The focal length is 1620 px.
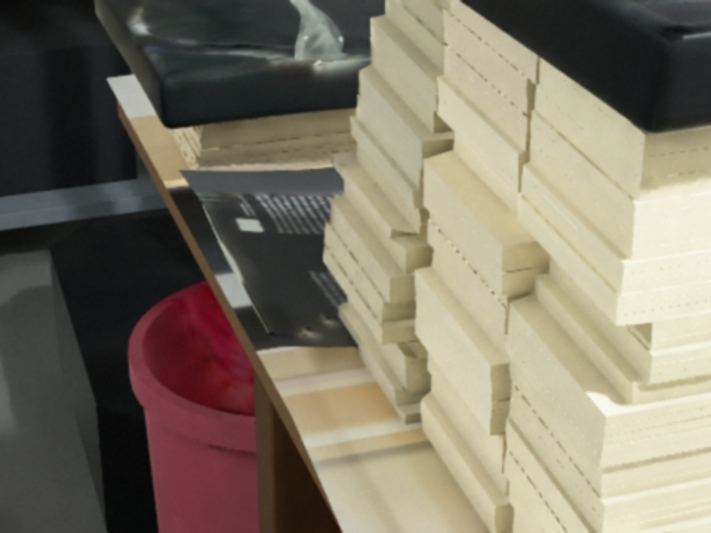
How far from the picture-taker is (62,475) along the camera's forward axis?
2408mm

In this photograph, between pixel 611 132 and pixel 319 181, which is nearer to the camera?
pixel 611 132

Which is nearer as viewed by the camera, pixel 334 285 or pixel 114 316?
pixel 334 285

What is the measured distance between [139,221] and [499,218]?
1.875 meters

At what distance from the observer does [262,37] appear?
123.0 centimetres

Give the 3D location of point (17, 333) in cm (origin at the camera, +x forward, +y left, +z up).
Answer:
(278.6, 58.3, -11.6)

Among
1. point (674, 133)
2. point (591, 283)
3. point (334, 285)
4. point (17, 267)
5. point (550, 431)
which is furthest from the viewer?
point (17, 267)

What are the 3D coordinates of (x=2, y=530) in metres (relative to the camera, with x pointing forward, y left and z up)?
(2.287, 0.499, -0.374)

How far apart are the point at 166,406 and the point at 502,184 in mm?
702

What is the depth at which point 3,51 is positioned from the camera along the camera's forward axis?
2.825 meters

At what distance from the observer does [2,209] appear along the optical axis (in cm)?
288.0

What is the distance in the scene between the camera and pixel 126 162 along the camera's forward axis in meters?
2.973

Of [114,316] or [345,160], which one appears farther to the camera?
[114,316]

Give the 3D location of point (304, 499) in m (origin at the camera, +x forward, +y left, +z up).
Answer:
(1.258, 0.040, -0.181)

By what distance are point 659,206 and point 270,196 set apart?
56.2 centimetres

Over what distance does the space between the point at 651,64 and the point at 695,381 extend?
153 mm

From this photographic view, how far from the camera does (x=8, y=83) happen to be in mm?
2835

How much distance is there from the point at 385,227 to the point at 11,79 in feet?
6.693

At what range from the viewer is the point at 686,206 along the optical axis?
0.671 meters

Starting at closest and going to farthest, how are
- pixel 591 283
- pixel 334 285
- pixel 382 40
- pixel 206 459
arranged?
1. pixel 591 283
2. pixel 382 40
3. pixel 334 285
4. pixel 206 459

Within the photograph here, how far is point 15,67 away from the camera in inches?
111.29

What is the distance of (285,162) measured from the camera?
4.128 ft

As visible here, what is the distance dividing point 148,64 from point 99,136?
176.3cm
